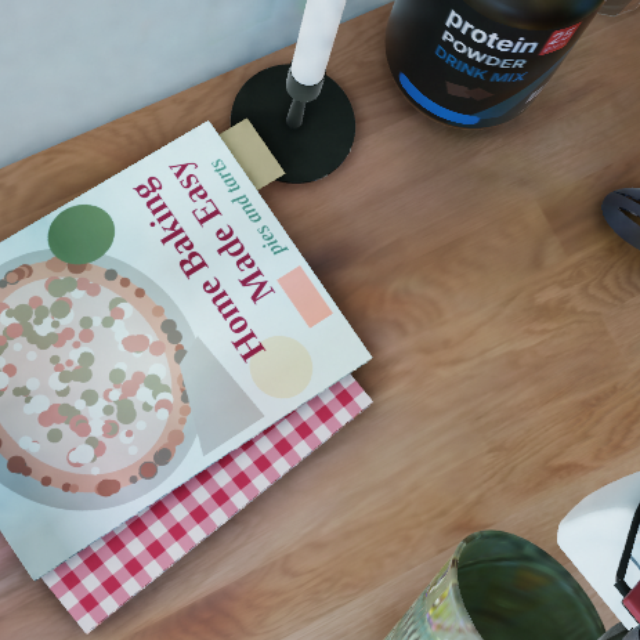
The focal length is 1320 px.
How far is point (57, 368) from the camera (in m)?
0.91
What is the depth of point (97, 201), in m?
0.93
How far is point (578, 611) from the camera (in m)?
0.86
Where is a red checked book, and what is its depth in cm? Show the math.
Pixel: (181, 521)
Opposite edges: (63, 606), (351, 376)
Size in the image = sqrt((351 - 63)^2 + (606 - 376)^2) = 369 px
Real size: about 25.6 cm
Depth = focal length * real size / size in the image = 1320 * 25.6 / 369 = 91.6 cm
